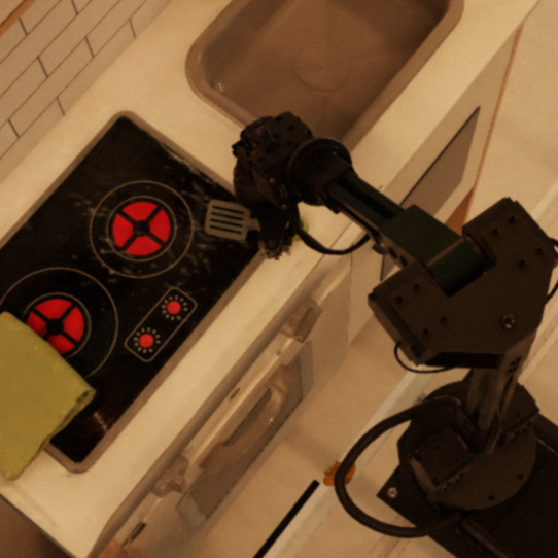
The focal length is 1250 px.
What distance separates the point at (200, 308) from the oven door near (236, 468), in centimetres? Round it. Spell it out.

Thirty-five centimetres.

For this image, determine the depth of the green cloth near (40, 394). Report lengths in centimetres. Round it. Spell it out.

One hundred five centimetres.

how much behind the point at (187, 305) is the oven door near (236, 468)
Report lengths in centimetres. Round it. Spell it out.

Twenty-nine centimetres.

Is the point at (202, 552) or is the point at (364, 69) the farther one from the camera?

The point at (202, 552).

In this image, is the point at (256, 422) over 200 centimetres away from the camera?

Nope.

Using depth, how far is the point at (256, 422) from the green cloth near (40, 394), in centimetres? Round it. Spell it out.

Twenty-three centimetres.

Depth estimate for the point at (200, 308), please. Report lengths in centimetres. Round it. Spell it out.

One hundred eight centimetres.

